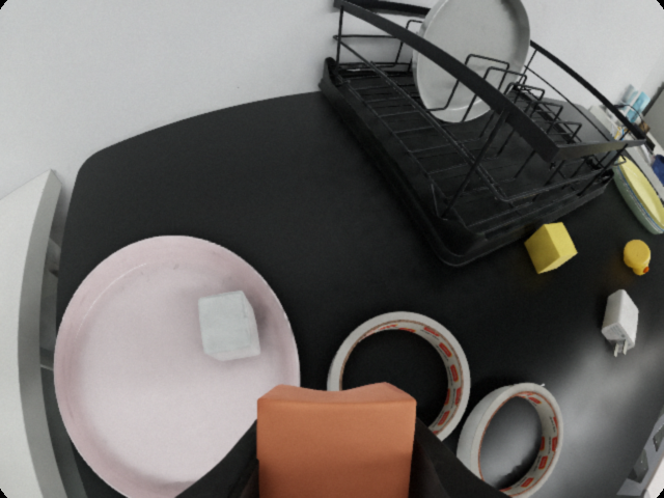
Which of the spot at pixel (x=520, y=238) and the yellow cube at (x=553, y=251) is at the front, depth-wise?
yellow cube at (x=553, y=251)
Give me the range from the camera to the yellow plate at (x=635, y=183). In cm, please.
34.0
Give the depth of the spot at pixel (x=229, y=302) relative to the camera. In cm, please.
14.5
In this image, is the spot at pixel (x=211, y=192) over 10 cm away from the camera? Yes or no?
yes
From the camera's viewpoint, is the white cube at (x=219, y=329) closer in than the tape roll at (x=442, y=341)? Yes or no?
yes
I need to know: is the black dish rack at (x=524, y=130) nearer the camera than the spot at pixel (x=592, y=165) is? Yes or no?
yes
